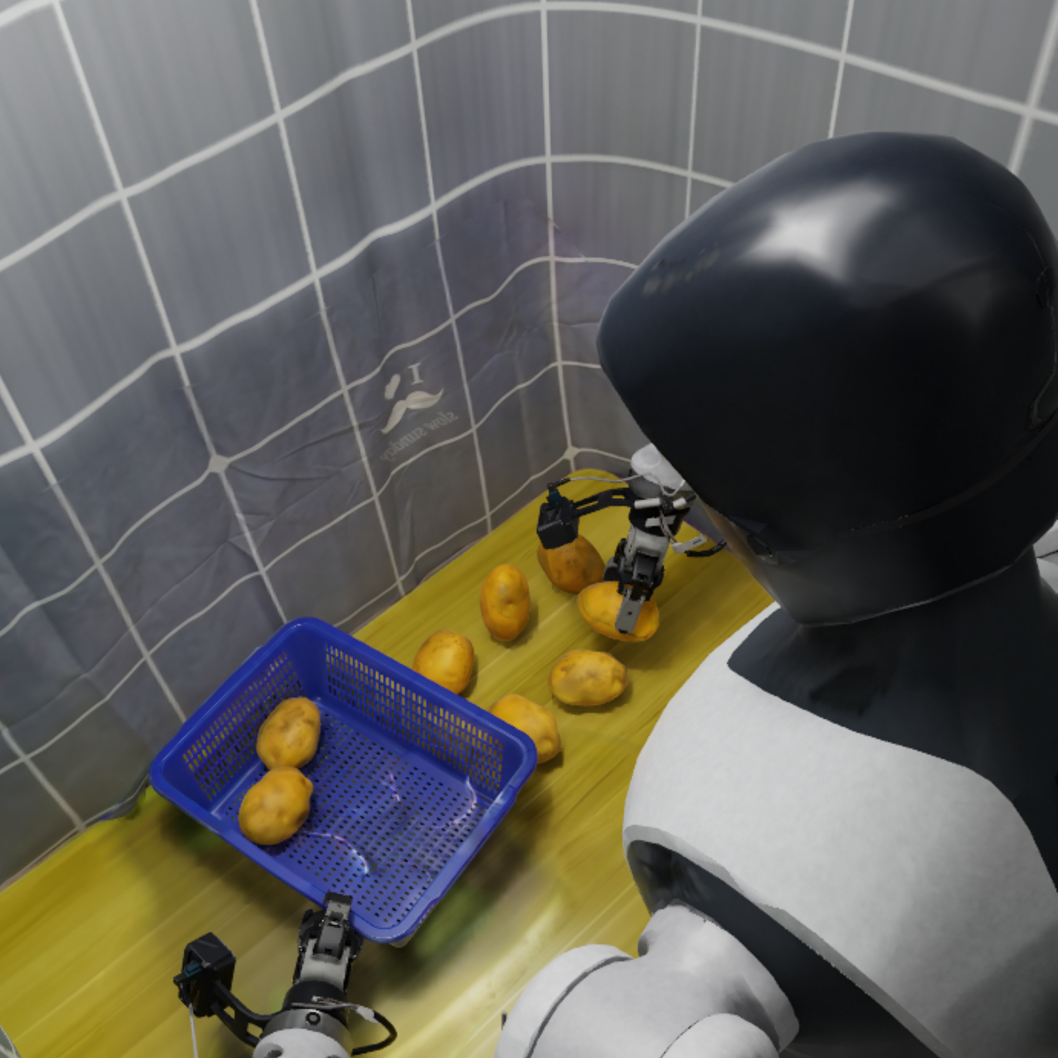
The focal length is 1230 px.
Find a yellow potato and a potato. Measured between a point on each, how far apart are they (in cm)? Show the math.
Yellow potato: pixel (499, 591), depth ~ 141.6 cm
Potato: pixel (595, 673), depth ~ 137.3 cm
Gap across the image ~ 14.0 cm
Depth gap = 141.6 - 137.3 = 4.3 cm
Total distance = sqrt(gap across the image**2 + depth gap**2) = sqrt(14.0**2 + 4.3**2) = 14.6 cm
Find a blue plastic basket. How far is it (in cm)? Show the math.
Location: (166, 768)
Opposite edges: (271, 874), (409, 668)
Apparent size = sqrt((409 - 271)**2 + (874 - 668)**2) = 248 px
Physical size ~ 26.4 cm
Distance = focal length * physical size / apparent size = 1230 * 26.4 / 248 = 130.9 cm
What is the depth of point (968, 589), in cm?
57.3
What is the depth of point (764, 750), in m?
0.66
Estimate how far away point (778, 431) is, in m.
0.53
